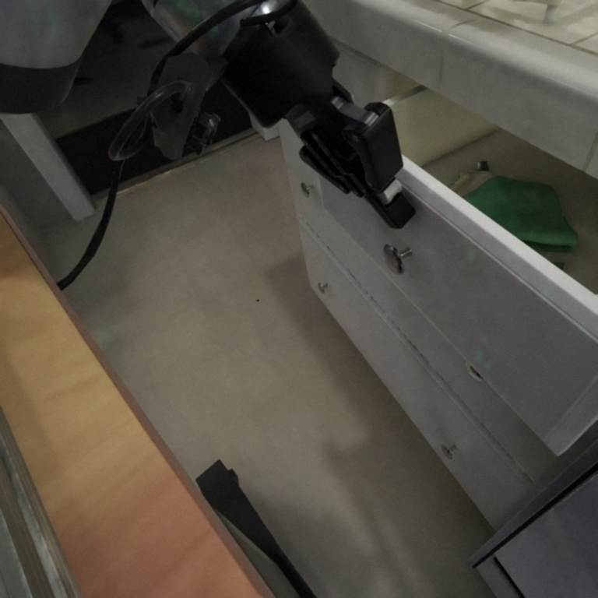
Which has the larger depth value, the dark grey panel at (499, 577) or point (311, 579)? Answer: point (311, 579)
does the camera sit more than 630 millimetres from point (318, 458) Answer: yes
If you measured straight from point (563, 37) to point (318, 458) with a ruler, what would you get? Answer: 962 millimetres
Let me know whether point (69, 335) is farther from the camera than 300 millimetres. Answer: no
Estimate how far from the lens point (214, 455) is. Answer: 1105 millimetres
